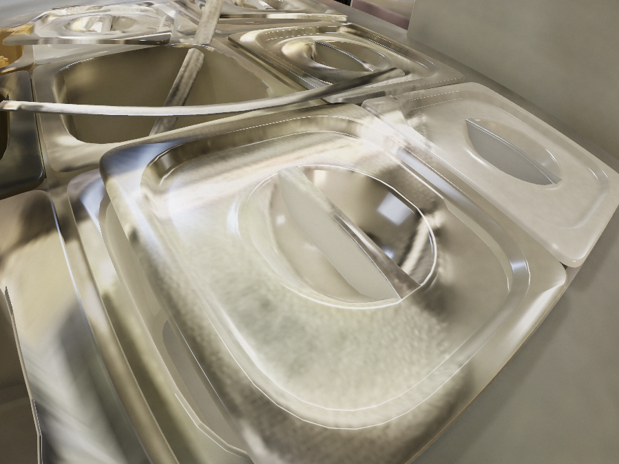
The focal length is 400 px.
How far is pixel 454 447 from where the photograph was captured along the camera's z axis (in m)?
0.10

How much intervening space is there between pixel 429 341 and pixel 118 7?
1.494 feet

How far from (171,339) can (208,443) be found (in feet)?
0.44

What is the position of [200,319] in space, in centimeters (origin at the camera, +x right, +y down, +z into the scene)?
(-3.1, 2.5, 10.9)

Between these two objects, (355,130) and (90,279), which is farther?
(355,130)

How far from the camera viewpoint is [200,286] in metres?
0.12

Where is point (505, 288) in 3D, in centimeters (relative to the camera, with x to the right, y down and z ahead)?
(8.1, 2.4, 15.0)

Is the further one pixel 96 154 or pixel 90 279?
pixel 96 154

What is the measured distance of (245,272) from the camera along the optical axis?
0.13m

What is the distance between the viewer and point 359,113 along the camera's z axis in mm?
223

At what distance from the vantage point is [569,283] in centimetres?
16.4

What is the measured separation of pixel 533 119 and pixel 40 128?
1.146 ft

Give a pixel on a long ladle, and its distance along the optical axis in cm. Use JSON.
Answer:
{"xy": [285, 101], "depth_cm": 22.6}

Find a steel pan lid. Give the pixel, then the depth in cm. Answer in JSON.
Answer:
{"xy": [232, 7], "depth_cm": 37.8}

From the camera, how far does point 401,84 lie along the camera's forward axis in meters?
0.28

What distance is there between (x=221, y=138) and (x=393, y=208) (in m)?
0.09

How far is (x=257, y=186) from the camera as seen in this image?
164mm

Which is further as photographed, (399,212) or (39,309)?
(399,212)

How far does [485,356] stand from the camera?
11.7cm
